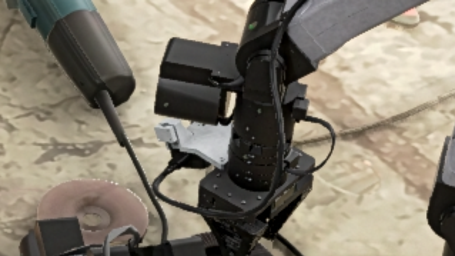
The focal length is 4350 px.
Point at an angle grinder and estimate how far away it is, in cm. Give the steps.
Location: (111, 86)
Edges: (64, 72), (111, 34)
Apparent size = √((111 − 64)² + (72 − 34)²) = 60 px
Physical size ≈ 5.9 cm
Distance = focal length × physical size ÷ apparent size = 4350 × 5.9 ÷ 60 = 427.8 cm
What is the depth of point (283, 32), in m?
3.85
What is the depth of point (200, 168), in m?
4.05
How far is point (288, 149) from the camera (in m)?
3.98
